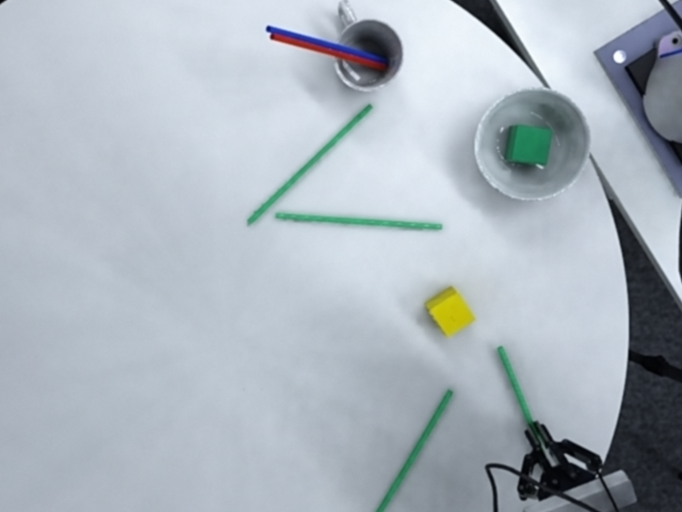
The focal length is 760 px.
[request] Please compute the straight-line distance between the yellow block at <454, 314> and the green straw at <349, 127>. Use mm.
[reply] About 308 millimeters.
[request] From the camera, how far is the red straw at <273, 35> (mm)?
[reply] About 885 millimeters.
[request] Let me check the distance from the green block at <531, 139> to the white bowl at <550, 180>. Use mm.
[reply] About 72 millimeters.
[request] what depth is the green block at <531, 139> at
Use mm.
[reply] About 1058 millimeters.
[request] What's the camera depth reading for the white bowl at <550, 180> (mm)?
[reply] About 1092 millimeters.
[request] What is the distance between the point at <535, 131> and the red straw at <273, 35>, measured point to point (mm)?
[reply] About 397 millimeters.
[request] Where along the depth axis is the point at <535, 131>, counting from the camera (mm)?
[reply] About 1057 millimeters.
[request] Along the viewing direction, how far away is the yellow block at <454, 314> (mm)?
[reply] About 1098 millimeters.
